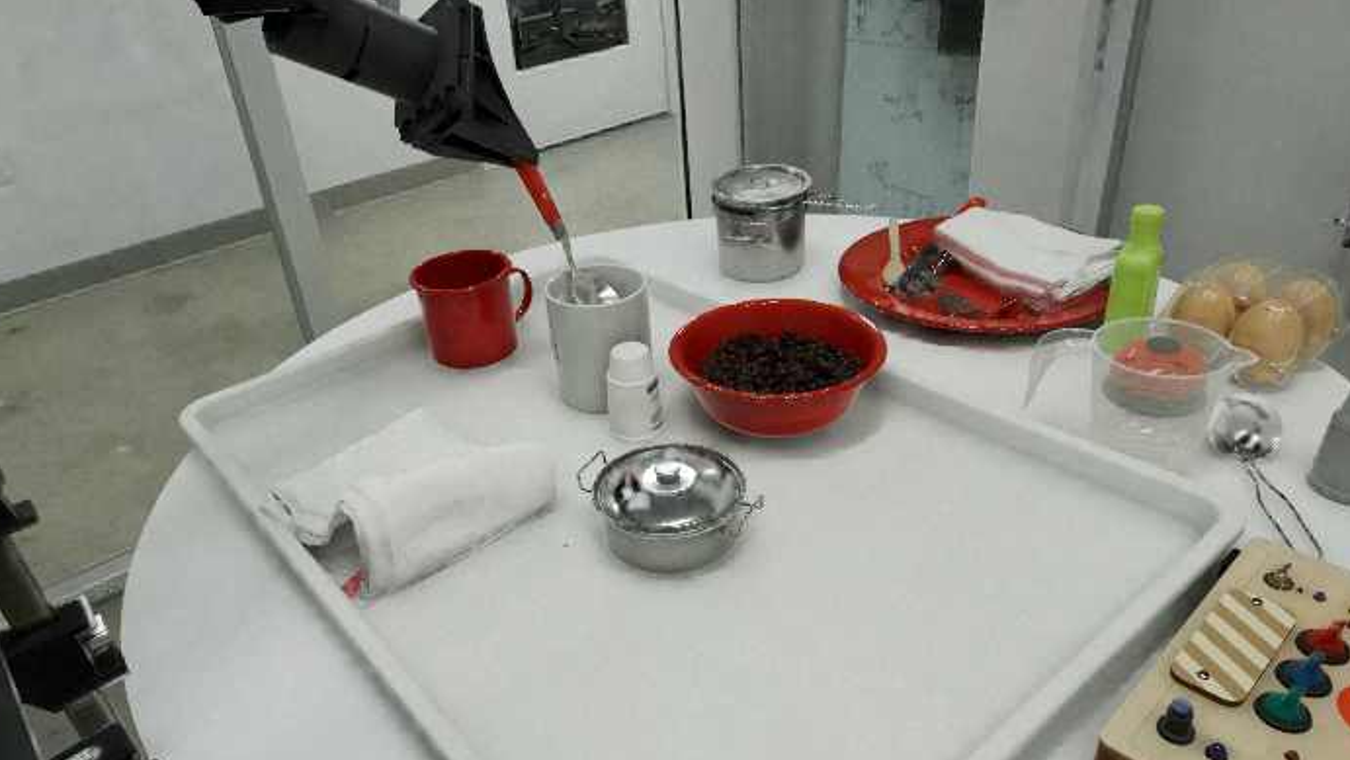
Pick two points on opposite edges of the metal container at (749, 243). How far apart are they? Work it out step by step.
Real size ≈ 8.7 cm
Endpoints: (717, 244), (804, 242)
Size in pixels = √((804 − 717)² + (244 − 242)²) = 87 px
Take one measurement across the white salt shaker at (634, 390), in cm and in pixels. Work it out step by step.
Real size ≈ 7.7 cm
Endpoints: (633, 342), (637, 443)
Size in pixels = √((637 − 633)² + (443 − 342)²) = 101 px
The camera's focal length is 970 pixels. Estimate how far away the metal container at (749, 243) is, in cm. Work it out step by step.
Distance = focal length × real size / size in pixels = 970 × 8.7 / 87 = 97.0 cm
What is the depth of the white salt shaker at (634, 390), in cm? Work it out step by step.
Distance = focal length × real size / size in pixels = 970 × 7.7 / 101 = 74.0 cm
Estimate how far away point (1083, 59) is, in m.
1.437
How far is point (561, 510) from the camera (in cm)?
67.1
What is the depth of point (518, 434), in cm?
76.0
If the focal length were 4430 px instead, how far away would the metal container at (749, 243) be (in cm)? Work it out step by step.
Distance = focal length × real size / size in pixels = 4430 × 8.7 / 87 = 443.0 cm
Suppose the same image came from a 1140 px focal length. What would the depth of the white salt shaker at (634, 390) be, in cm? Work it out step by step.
Distance = focal length × real size / size in pixels = 1140 × 7.7 / 101 = 86.9 cm
